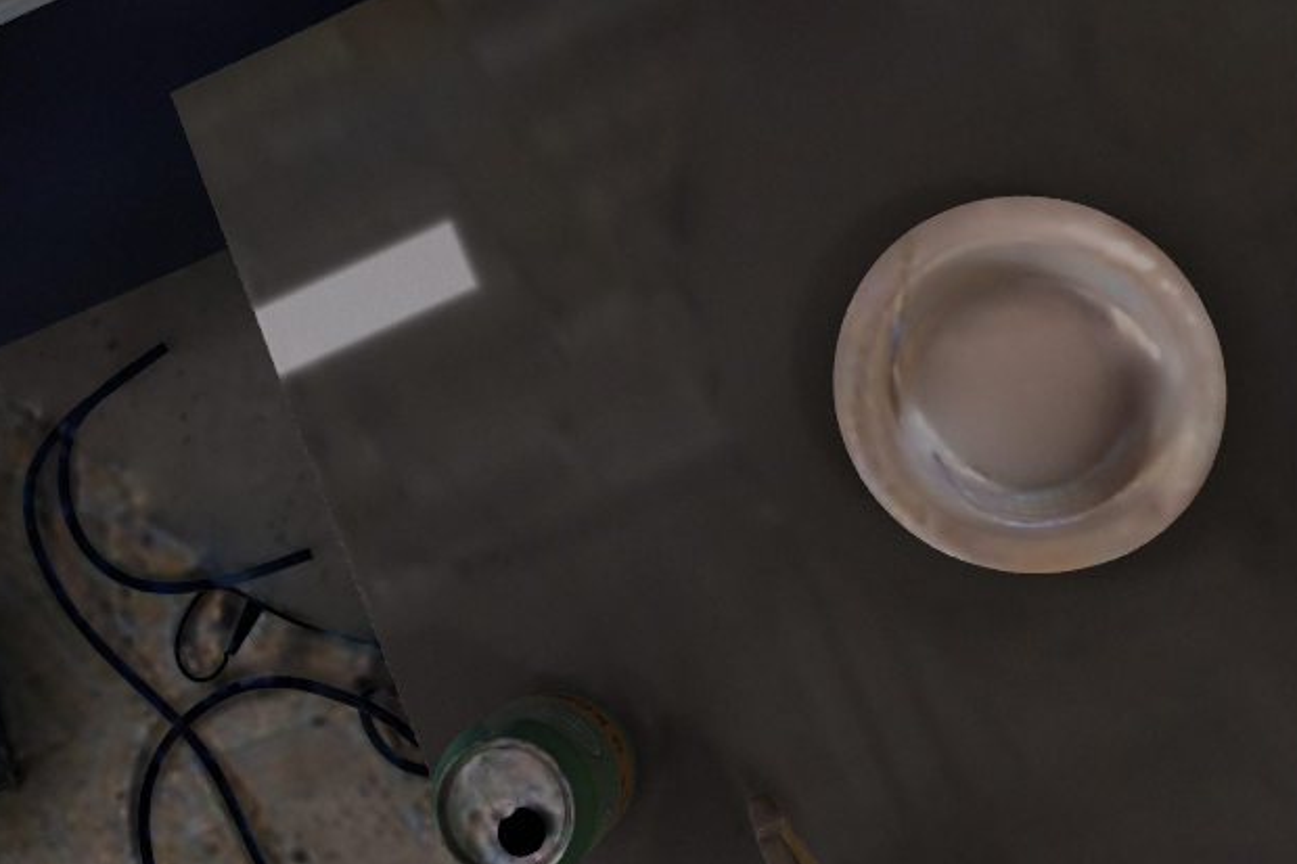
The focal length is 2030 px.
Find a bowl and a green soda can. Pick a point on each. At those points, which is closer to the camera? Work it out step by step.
Bowl: at (996, 400), depth: about 85.8 cm
Green soda can: at (563, 796), depth: about 76.8 cm
Compare the depths: 76.8 < 85.8
Closer to the camera: green soda can
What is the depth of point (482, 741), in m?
0.77
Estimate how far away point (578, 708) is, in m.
0.84
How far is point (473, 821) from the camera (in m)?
0.78
